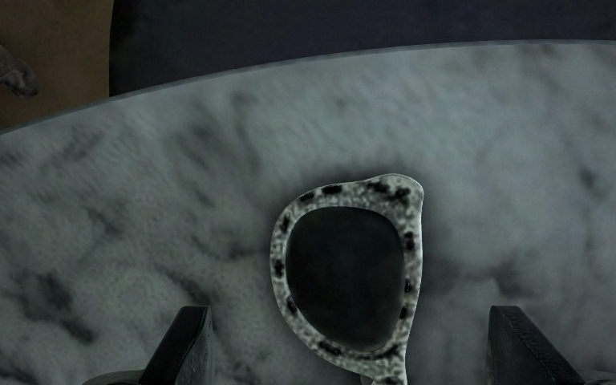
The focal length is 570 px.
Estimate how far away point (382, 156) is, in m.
0.17
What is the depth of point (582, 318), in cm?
18.1
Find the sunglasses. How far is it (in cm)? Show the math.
Position in the image: (338, 297)
Edges: (344, 368), (347, 183)
Apparent size = sqrt((347 - 344)^2 + (368 - 183)^2) = 185 px
Real size ≈ 5.3 cm
Depth = focal length * real size / apparent size = 570 * 5.3 / 185 = 16.3 cm
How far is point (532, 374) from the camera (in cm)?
10.9
